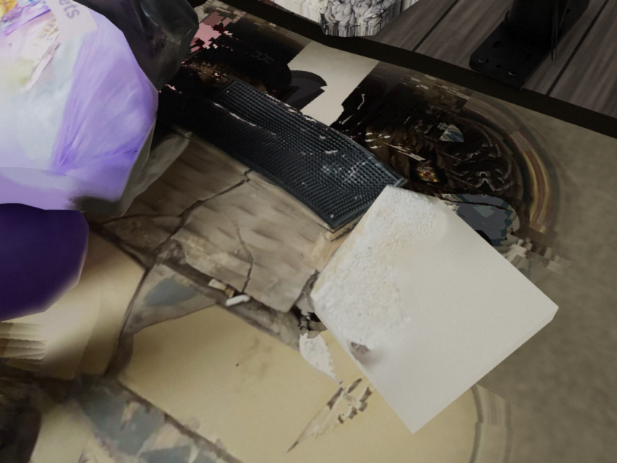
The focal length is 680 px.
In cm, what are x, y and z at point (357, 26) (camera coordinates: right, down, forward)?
(6.0, -24.9, 83.2)

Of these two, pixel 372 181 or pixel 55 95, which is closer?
pixel 55 95

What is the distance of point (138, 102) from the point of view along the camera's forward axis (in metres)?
0.63

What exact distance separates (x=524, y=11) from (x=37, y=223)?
0.57m

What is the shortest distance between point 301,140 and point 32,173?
385mm

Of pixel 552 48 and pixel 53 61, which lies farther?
pixel 552 48

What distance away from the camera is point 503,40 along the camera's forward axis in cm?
80.9

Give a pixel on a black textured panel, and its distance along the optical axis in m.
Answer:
(296, 177), 0.842 m

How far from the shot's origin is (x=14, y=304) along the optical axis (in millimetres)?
647

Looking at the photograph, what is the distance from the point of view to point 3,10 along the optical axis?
638mm

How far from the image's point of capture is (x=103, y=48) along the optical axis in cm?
63.4

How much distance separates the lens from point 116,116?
1.995 ft

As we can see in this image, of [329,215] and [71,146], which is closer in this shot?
[71,146]

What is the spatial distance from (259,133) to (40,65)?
0.33 meters

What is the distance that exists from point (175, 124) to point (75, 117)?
12.17 inches

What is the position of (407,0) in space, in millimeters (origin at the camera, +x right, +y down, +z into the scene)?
(126, -294, 869)

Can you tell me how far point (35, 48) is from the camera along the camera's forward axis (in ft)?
2.02

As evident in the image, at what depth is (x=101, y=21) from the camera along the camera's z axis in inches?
25.54
